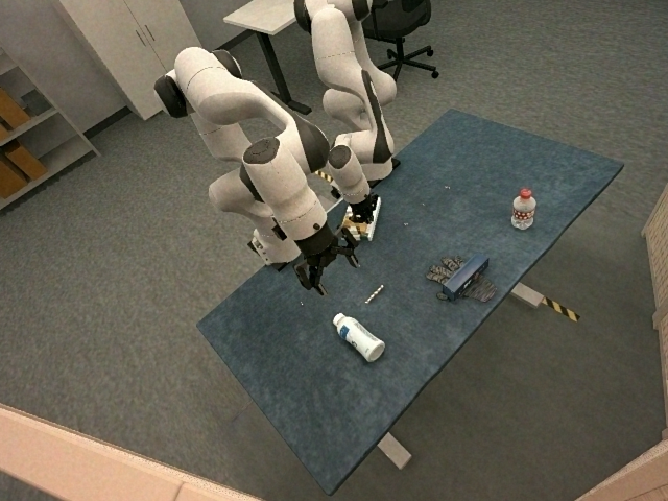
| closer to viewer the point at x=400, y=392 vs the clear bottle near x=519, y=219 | the point at x=400, y=392 |
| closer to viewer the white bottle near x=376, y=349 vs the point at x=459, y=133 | the white bottle near x=376, y=349 |
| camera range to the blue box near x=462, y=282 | 116.8 cm |
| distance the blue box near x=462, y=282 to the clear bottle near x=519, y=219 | 29.5 cm |
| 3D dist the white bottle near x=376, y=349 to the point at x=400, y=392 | 13.1 cm |
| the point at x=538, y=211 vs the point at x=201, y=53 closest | the point at x=201, y=53 |
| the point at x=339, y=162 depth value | 109.0 cm |
